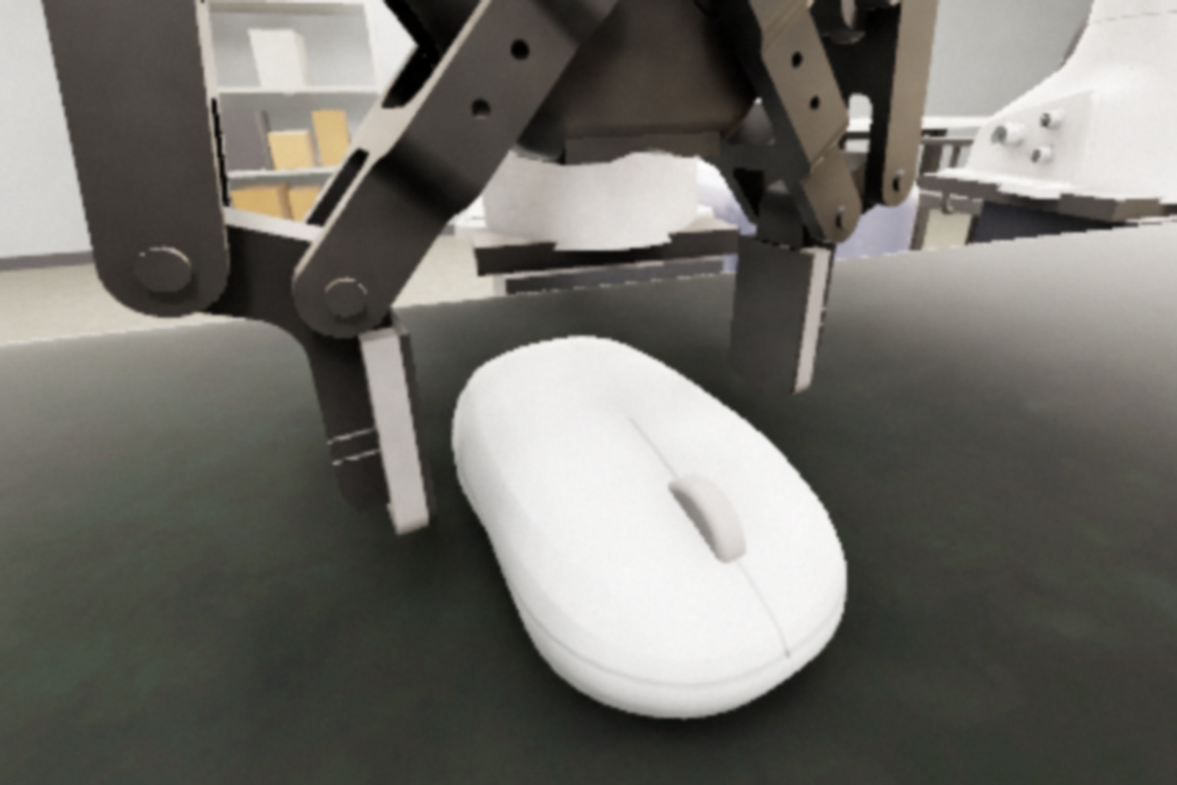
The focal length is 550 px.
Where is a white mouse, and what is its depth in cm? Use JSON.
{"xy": [571, 455], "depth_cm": 10.5}
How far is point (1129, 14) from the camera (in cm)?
44.2
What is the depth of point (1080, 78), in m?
0.479
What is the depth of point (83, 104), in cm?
5.5
